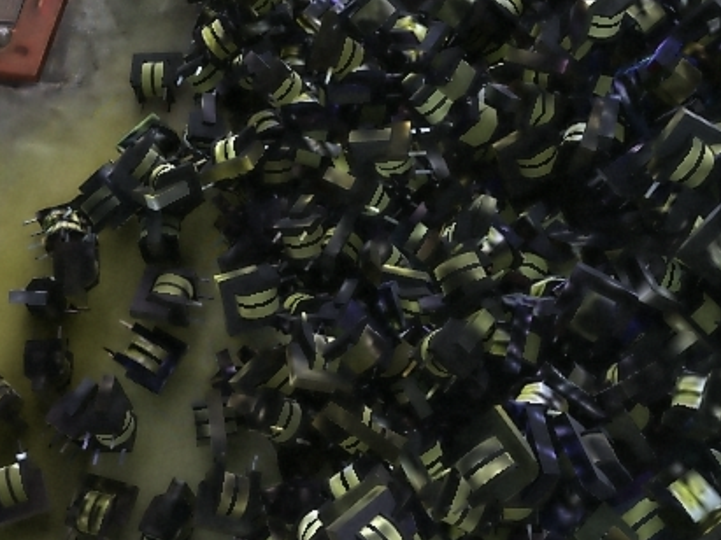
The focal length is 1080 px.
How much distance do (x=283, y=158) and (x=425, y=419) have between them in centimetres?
8.2

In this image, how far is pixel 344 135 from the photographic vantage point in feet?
1.03

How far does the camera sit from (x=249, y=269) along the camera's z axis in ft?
0.85

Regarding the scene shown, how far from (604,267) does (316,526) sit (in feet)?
0.27

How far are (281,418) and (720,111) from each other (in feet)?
0.37

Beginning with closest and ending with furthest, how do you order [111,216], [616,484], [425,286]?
1. [616,484]
2. [425,286]
3. [111,216]

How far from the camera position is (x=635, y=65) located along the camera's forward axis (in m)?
0.25

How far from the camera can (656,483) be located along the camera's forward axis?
21.1cm

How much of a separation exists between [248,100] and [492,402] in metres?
0.11

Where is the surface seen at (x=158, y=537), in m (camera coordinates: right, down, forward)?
(-0.048, 0.063, 0.254)

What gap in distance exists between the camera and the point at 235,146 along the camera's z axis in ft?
0.90

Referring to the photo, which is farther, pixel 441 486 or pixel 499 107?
pixel 499 107

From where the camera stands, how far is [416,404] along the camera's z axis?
255 millimetres

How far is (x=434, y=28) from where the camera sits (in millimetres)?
275

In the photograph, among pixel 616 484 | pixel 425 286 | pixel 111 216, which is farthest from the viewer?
pixel 111 216

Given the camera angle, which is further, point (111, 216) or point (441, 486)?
point (111, 216)

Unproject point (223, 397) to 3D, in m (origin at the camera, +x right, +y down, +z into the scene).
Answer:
(-0.034, 0.031, 0.266)

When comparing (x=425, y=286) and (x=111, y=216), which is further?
(x=111, y=216)

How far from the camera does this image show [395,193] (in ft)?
0.89

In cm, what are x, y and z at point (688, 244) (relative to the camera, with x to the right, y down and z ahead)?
(6.5, -0.5, 22.0)

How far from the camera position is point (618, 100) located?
25.3 centimetres

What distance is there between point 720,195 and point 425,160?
0.225 feet

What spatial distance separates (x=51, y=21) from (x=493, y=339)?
0.18 metres
